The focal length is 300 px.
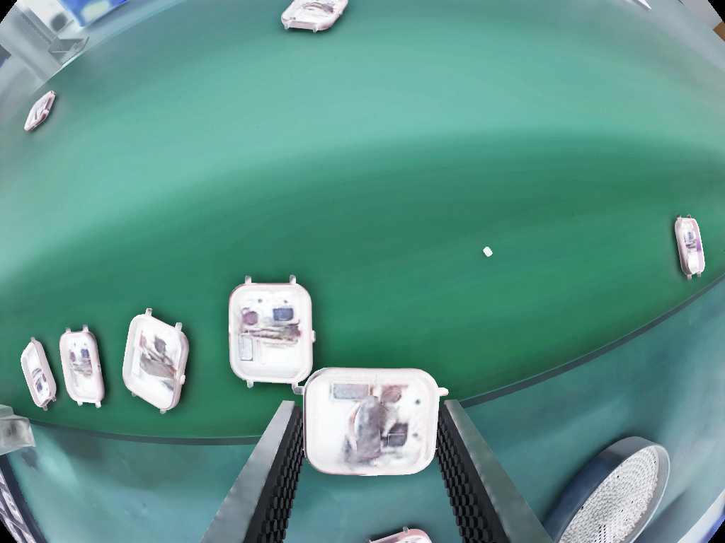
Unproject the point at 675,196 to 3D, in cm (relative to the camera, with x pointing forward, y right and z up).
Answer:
(15.3, 26.5, 6.3)

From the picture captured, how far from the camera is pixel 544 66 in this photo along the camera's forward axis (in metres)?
0.163

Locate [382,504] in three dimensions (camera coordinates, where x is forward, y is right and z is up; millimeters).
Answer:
(127, 11, -124)

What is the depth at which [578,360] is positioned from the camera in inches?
5.39

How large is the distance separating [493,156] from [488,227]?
0.043 meters

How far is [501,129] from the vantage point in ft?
0.505

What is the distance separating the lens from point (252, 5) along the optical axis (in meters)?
0.170

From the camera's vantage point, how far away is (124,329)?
0.137 m

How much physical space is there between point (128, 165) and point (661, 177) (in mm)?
404

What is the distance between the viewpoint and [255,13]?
0.168m

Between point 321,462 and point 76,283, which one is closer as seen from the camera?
point 321,462

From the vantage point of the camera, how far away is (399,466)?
9.3 cm

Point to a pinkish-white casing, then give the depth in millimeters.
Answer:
(403,421), 96 millimeters

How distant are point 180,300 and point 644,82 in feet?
1.454

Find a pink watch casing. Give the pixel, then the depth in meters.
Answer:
[688,247], 0.139 meters

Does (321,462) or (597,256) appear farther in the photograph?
(597,256)

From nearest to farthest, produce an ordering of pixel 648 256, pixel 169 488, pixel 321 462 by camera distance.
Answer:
pixel 321 462 < pixel 169 488 < pixel 648 256

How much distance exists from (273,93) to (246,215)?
80 mm

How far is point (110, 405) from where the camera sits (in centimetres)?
13.1
